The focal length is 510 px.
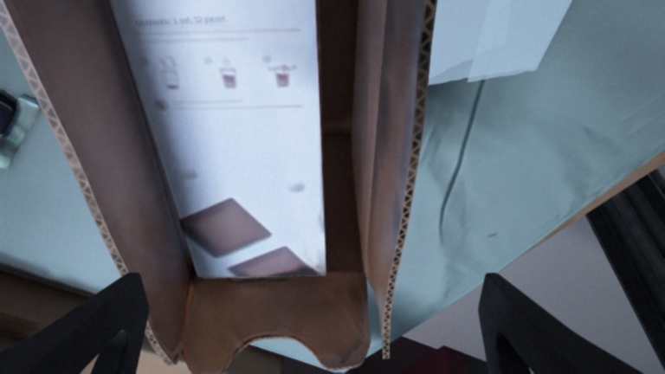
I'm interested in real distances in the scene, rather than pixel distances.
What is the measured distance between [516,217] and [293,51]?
0.345 meters

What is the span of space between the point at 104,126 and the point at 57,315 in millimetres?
429

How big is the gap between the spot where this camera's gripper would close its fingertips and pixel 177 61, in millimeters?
107

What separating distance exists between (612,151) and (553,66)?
0.351 ft

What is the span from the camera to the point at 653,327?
0.532m

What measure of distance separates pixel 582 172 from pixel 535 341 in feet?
1.238

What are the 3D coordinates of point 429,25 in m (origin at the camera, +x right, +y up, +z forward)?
(0.026, 0.042, 0.135)

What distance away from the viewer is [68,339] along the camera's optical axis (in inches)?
3.88

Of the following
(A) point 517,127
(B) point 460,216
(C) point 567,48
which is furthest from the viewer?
(B) point 460,216

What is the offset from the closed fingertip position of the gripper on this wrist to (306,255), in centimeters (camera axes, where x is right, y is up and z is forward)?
(-0.8, -0.9, 13.5)

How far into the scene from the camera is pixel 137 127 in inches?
8.31

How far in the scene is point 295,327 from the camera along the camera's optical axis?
0.275 m

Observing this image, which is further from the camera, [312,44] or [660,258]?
[660,258]

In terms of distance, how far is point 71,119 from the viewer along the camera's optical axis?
0.156 m

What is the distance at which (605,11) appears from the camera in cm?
33.6

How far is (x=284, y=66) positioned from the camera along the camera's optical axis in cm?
19.5

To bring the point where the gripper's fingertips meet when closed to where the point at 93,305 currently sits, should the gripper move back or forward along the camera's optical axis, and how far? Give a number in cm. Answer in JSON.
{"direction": "back", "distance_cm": 2.4}

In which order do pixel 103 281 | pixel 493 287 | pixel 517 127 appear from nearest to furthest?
pixel 493 287 < pixel 517 127 < pixel 103 281

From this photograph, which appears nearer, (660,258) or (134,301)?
(134,301)

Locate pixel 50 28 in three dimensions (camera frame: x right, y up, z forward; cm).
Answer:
(-8.1, 4.6, 14.7)

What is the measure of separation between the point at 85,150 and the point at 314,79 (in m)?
0.086

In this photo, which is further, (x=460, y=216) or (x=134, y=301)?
(x=460, y=216)

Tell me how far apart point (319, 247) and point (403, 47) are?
12.8 cm

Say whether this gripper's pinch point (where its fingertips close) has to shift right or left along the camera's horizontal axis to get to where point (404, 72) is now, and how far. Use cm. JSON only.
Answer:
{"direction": "right", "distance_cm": 2.9}

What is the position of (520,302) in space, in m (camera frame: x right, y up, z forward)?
(0.042, -0.026, 0.113)

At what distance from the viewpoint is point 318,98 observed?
206mm

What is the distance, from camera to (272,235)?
10.19 inches
